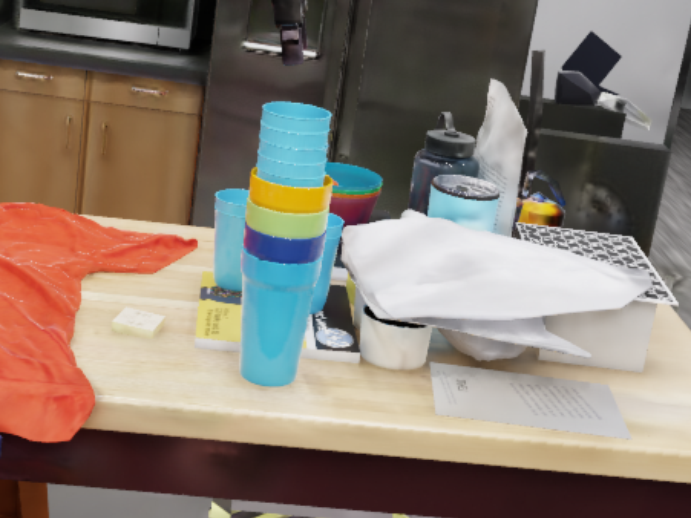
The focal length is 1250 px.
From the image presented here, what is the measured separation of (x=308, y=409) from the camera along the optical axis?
1.328 m

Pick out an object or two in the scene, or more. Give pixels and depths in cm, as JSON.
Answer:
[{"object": "light blue cup", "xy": [307, 114], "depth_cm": 133.1}, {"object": "teal tumbler", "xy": [469, 218], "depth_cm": 155.5}, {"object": "leaflet", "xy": [492, 385], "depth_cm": 144.8}, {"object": "blue plastic tumbler", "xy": [290, 298], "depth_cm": 132.6}, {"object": "white crumpled cloth", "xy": [463, 284], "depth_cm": 146.0}]

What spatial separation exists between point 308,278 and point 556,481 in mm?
353

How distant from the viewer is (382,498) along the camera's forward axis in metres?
1.370

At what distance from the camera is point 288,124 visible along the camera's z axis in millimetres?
1265

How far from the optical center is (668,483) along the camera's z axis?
4.543 ft

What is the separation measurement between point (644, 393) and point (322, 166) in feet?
1.614

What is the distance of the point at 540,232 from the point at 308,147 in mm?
532

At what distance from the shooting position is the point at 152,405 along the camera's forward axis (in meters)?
1.297

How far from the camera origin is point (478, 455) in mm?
1339

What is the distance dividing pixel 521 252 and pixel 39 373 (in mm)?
603

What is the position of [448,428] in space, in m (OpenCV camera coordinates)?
(0.108, 0.179, 1.331)

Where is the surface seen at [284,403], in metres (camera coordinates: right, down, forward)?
(-0.066, 0.154, 1.334)

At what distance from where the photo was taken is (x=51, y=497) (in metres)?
3.003

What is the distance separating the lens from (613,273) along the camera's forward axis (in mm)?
1544
